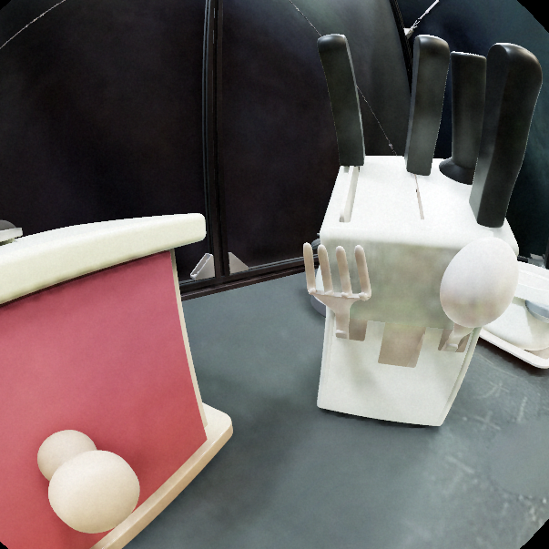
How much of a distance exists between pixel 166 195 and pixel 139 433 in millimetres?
274

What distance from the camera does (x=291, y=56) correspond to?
32.5 centimetres

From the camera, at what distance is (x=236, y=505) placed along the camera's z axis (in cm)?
7.6

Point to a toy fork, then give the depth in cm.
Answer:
(334, 303), 9.3 cm

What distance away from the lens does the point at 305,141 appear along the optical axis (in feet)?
1.25

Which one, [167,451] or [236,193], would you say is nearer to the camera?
[167,451]

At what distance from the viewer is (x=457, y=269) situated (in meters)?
0.07

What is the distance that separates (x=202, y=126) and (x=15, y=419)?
1.092ft

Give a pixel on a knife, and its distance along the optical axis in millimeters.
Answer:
(426, 45), 48 millimeters

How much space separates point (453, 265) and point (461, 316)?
0.060ft

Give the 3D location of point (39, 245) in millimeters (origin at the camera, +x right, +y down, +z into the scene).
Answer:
(-49, -6, 37)

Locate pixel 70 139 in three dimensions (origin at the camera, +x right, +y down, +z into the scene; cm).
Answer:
(-22.4, -15.1, 19.4)

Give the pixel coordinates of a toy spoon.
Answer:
(492, 266)

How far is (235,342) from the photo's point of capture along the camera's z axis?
208mm

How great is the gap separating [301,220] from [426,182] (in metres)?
0.33

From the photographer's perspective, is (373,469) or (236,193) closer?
(373,469)

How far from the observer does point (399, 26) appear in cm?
46.3

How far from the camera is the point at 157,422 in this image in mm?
73

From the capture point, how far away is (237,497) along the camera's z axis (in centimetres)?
8.0

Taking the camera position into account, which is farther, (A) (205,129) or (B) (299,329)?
(A) (205,129)
